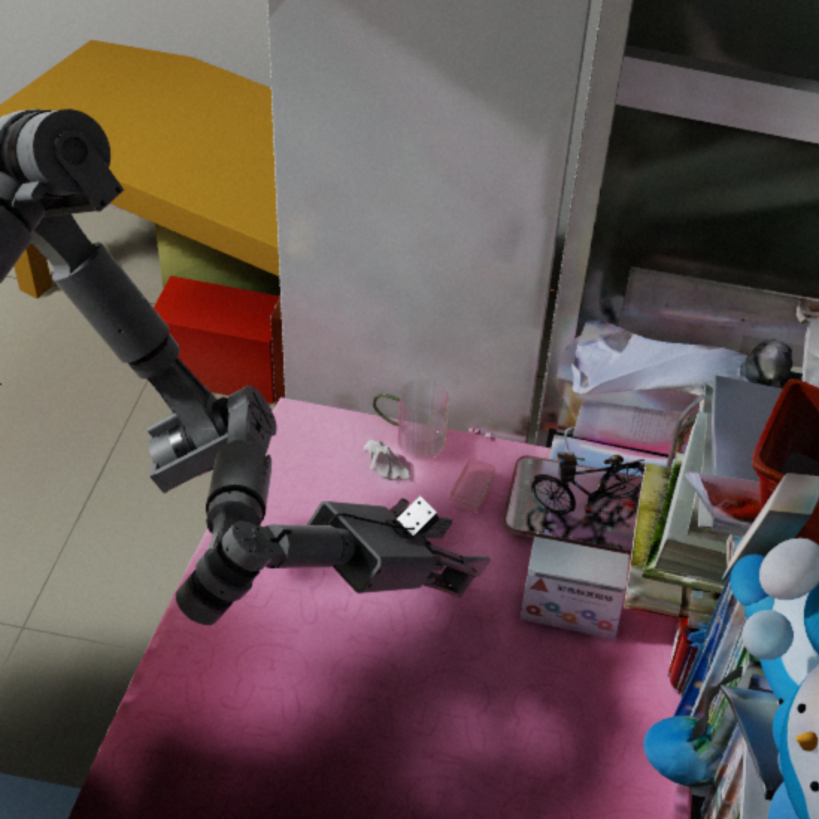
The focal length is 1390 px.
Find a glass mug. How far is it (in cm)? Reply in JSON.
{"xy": [418, 399], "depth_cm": 174.0}
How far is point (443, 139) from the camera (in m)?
1.46
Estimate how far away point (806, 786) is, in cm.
104.9
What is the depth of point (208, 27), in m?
2.72
